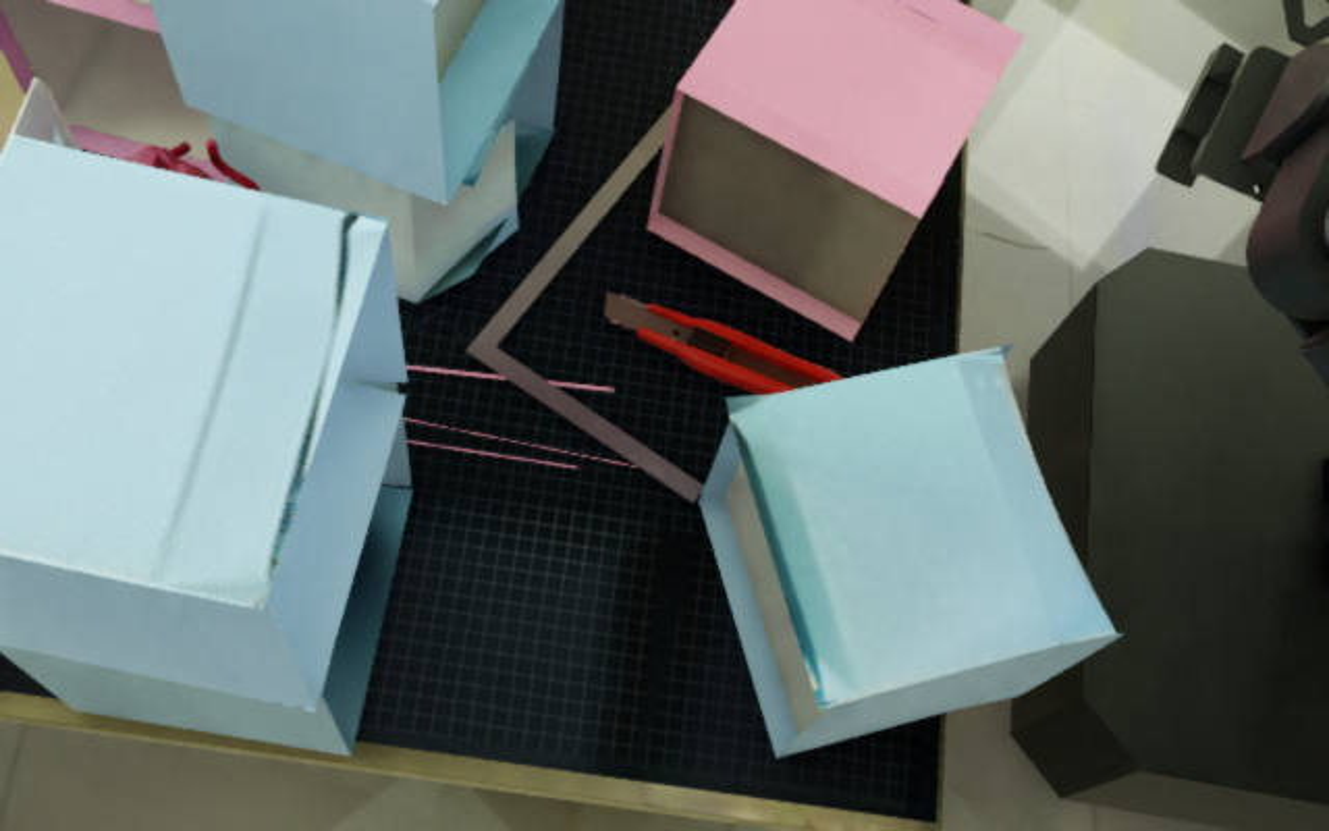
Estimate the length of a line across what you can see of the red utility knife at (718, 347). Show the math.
Real span ≈ 3.4 cm
Edges: (707, 375), (728, 326)
Span in the image = √((728 - 707)² + (375 - 326)²) = 53 px
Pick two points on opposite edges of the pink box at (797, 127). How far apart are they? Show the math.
Real span ≈ 15.2 cm
Edges: (689, 67), (930, 200)
Span in the image = √((930 - 689)² + (200 - 67)²) = 275 px
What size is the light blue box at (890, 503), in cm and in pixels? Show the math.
Real span ≈ 19.2 cm
Edges: (852, 378), (953, 710)
Span in the image = √((953 - 852)² + (710 - 378)²) = 347 px
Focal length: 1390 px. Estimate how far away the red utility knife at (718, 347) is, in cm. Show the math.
Distance from the camera = focal length · real span / span in the image = 1390 · 3.4 / 53 = 89.2 cm
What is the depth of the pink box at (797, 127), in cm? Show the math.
Distance from the camera = focal length · real span / span in the image = 1390 · 15.2 / 275 = 76.8 cm
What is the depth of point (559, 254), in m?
0.888
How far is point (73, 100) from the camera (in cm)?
88.9
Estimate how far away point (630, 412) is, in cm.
85.5
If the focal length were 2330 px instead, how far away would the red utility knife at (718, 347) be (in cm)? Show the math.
Distance from the camera = focal length · real span / span in the image = 2330 · 3.4 / 53 = 149.5 cm
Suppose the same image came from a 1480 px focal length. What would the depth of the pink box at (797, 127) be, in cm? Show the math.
Distance from the camera = focal length · real span / span in the image = 1480 · 15.2 / 275 = 81.8 cm
